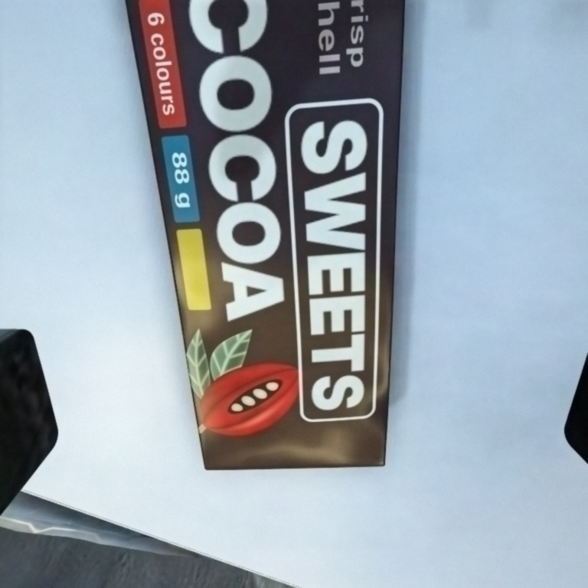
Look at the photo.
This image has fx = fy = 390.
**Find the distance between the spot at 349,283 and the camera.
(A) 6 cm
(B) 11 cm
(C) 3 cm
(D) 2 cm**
B

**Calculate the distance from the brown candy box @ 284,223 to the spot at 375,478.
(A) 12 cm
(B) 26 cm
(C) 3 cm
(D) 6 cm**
A

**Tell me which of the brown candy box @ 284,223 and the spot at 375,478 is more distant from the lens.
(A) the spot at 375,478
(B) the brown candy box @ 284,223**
A

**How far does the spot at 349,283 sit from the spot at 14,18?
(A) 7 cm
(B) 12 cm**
B

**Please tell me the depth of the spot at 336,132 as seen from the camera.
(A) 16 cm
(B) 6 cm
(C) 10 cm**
C

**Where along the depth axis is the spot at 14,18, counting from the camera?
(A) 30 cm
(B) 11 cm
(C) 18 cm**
B

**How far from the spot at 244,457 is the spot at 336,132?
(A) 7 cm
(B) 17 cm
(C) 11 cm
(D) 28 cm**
C

